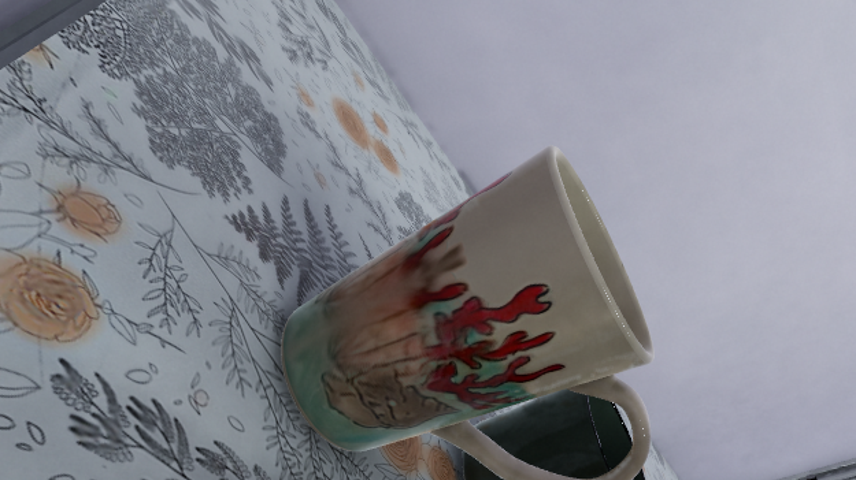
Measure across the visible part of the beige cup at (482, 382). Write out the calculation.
Physical size ≈ 13.0 cm
Endpoints: (387, 444), (632, 286)
Size in the image = √((632 - 387)² + (444 - 286)²) = 292 px
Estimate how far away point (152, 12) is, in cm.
26.6
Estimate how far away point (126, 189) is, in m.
0.211
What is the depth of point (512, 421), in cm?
34.0
